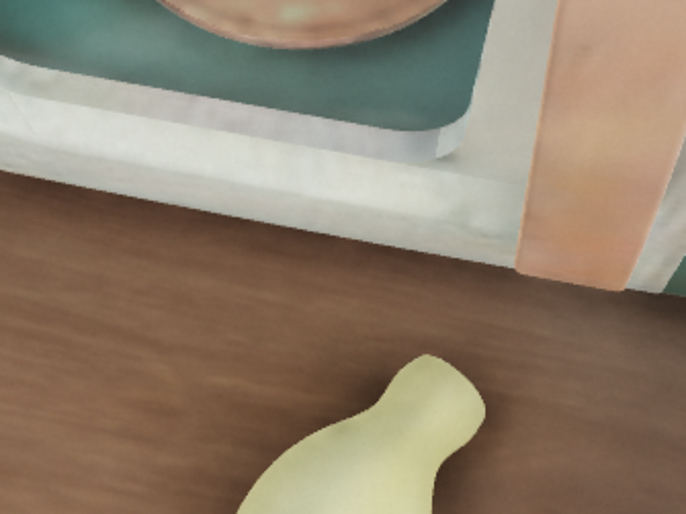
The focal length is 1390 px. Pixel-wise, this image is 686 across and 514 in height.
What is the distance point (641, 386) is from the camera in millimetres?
258

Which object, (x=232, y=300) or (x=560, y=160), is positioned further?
(x=232, y=300)

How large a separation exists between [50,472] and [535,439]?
0.09 meters

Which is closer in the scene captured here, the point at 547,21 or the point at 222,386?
the point at 547,21

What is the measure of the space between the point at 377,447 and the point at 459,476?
0.096 ft

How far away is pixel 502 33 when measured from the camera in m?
0.20

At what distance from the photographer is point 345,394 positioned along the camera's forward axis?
0.842ft

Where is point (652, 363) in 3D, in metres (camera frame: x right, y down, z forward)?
(0.058, 0.020, 0.260)

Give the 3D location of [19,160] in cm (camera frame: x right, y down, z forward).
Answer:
(-6.0, -1.8, 25.4)

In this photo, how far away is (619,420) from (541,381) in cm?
1.6

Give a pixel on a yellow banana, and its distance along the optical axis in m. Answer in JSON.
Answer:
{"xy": [334, 500], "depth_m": 0.219}

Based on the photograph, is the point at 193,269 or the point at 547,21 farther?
the point at 193,269

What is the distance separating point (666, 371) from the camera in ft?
0.85

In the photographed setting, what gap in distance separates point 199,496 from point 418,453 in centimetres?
4.4

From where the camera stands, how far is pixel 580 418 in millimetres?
256

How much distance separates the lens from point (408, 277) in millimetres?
266

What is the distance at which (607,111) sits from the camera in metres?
0.17

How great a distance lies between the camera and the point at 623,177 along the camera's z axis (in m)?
0.19
